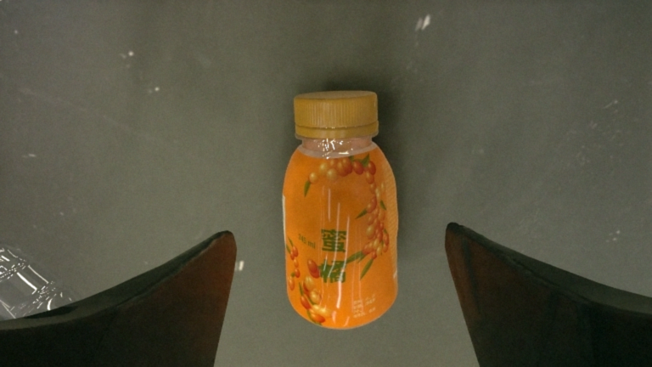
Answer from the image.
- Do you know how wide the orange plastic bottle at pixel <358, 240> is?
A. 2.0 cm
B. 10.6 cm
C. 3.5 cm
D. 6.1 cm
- D
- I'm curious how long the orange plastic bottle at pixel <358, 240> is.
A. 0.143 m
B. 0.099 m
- B
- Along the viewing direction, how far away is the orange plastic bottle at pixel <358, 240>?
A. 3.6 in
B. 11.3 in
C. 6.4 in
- C
